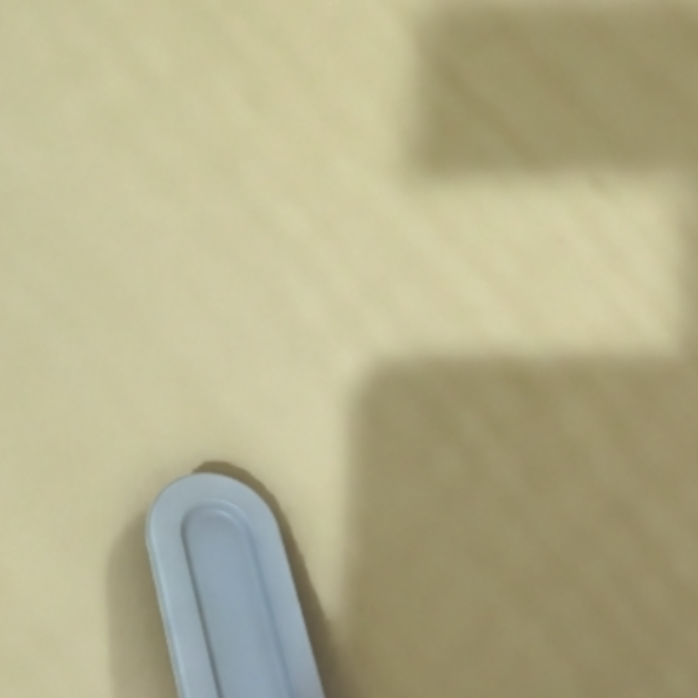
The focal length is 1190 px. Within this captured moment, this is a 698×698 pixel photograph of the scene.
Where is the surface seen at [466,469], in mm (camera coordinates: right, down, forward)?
(17, 17, 170)

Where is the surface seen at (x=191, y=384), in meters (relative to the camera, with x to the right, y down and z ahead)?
(-0.023, 0.005, 0.176)

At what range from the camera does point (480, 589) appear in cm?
16.4

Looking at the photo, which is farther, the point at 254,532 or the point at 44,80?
the point at 44,80

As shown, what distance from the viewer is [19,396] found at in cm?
17.7

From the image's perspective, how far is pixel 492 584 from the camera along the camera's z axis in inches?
6.47

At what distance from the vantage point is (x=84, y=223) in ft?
0.61

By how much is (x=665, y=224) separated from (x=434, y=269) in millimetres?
36

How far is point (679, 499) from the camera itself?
0.17 metres

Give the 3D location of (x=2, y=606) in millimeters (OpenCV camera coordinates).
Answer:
(-48, 36, 168)

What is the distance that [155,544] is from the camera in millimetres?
156

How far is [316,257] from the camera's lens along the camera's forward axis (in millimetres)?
181

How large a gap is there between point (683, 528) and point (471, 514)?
3.0 cm

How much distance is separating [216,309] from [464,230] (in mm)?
39

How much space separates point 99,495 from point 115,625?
19 millimetres

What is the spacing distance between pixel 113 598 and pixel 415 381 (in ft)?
0.17

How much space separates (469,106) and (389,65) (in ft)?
0.05

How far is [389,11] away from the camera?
0.634 feet

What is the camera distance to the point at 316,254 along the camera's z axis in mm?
181

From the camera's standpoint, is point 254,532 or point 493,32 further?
point 493,32
